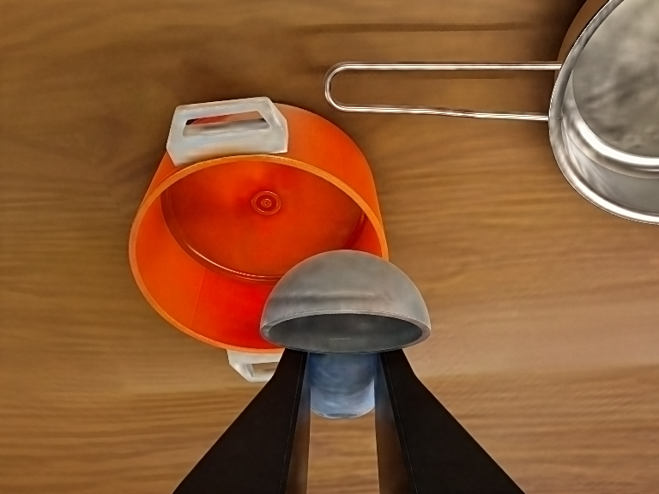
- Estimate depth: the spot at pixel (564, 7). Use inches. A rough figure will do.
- Approximately 9 inches.
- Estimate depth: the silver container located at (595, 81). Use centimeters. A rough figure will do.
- About 25 centimeters from the camera.
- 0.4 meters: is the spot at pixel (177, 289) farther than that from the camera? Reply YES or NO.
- NO
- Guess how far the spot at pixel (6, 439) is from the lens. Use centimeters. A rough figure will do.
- It's roughly 38 centimeters from the lens.
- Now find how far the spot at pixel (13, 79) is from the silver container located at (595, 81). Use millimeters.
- About 193 millimeters, straight-line.
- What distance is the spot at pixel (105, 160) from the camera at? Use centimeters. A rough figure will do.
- Somewhere near 28 centimeters.
